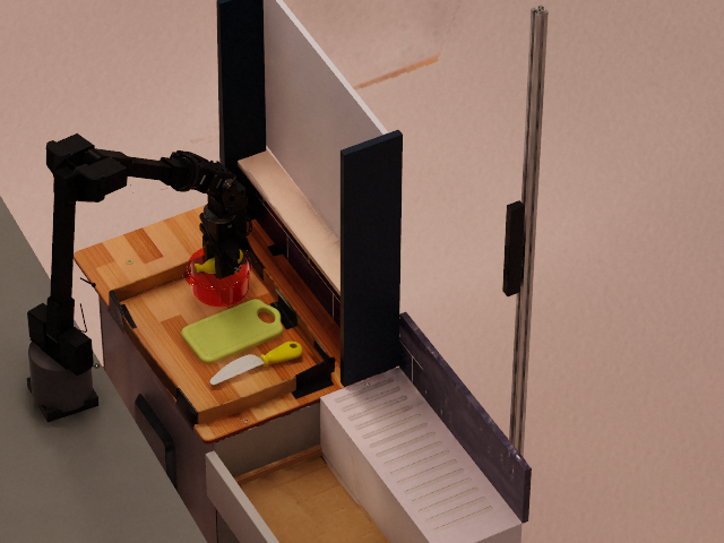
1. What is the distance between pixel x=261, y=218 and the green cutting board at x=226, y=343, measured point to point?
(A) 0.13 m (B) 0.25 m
B
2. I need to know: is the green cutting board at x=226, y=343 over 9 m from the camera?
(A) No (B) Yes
A
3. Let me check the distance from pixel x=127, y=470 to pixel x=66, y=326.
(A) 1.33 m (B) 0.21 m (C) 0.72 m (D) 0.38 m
B
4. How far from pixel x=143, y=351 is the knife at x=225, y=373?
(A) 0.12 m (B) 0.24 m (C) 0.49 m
A
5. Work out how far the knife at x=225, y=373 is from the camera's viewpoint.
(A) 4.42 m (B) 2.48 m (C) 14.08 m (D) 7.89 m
A
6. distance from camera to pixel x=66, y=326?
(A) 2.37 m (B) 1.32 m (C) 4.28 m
C
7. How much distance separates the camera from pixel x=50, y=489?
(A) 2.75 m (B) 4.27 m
B
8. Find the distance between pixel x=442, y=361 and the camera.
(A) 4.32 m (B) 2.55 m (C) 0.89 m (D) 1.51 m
A
